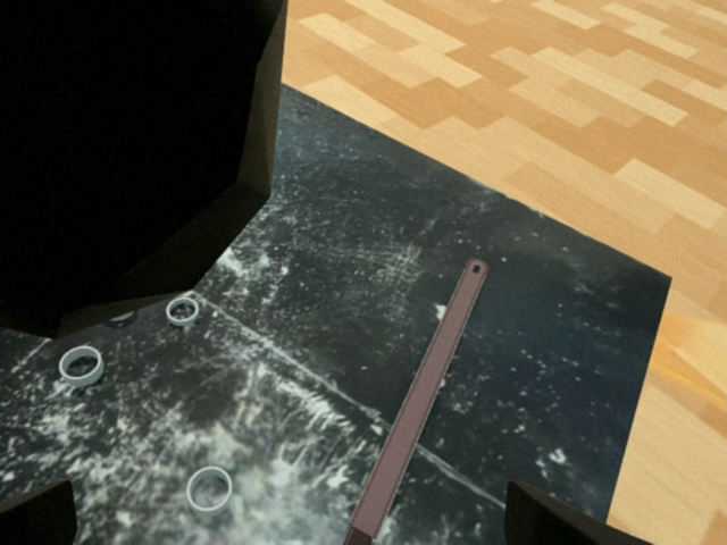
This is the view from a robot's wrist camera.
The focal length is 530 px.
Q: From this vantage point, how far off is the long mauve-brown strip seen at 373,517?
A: About 9.8 inches
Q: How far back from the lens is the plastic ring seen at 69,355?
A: About 10.8 inches
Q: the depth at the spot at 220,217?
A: About 0.7 inches
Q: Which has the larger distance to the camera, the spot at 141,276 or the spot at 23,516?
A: The spot at 23,516
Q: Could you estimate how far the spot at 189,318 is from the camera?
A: About 11.9 inches
